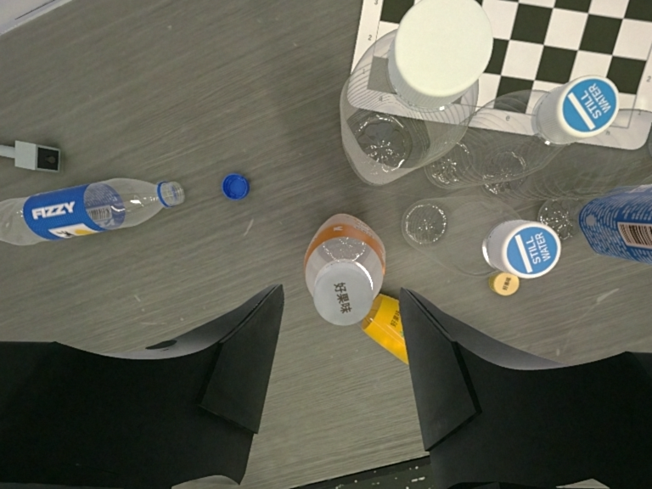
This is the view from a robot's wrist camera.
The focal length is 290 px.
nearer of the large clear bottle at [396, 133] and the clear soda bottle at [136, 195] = large clear bottle
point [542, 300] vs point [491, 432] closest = point [491, 432]
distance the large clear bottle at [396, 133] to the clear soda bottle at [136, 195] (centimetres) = 29.7
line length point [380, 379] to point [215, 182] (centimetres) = 33.6
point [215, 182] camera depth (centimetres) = 36.2
